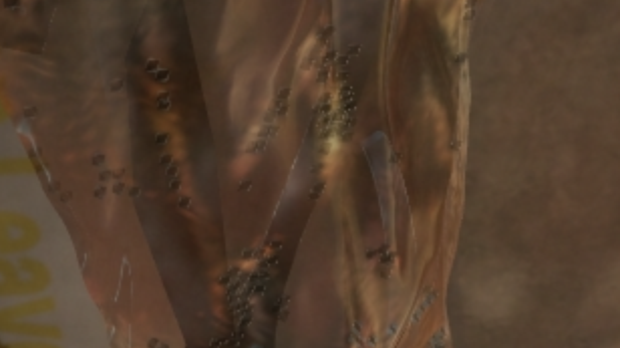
the point at (x=534, y=91) separation from fingertips - 6.3 centimeters.
